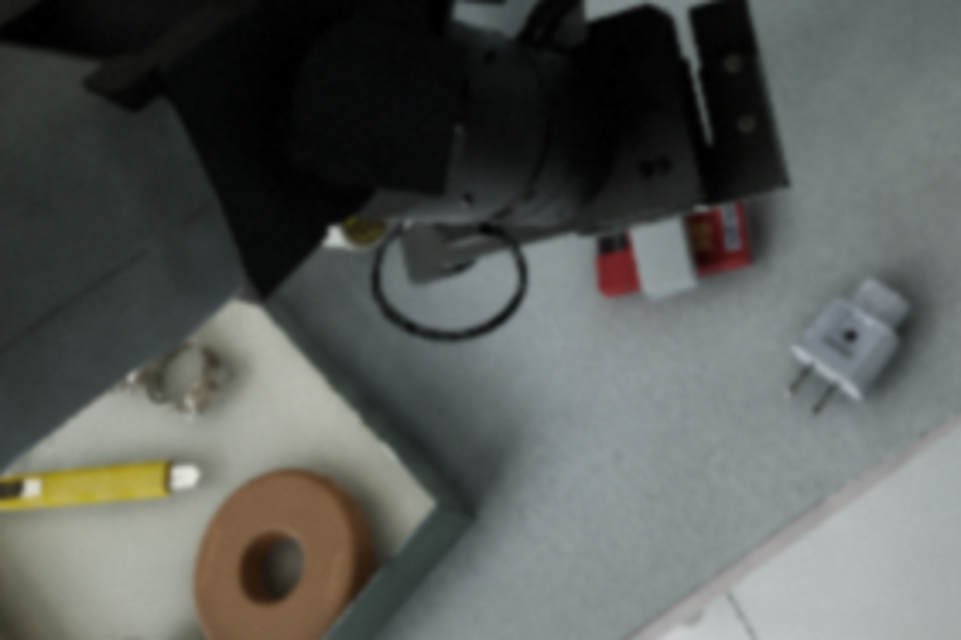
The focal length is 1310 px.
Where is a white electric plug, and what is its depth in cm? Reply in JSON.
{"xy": [853, 330], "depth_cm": 52.3}
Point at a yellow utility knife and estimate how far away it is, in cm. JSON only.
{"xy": [42, 494], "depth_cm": 64.6}
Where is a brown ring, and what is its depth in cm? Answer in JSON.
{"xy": [271, 515], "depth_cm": 58.5}
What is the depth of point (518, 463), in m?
0.57
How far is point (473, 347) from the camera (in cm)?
60.3
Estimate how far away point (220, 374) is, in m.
0.63
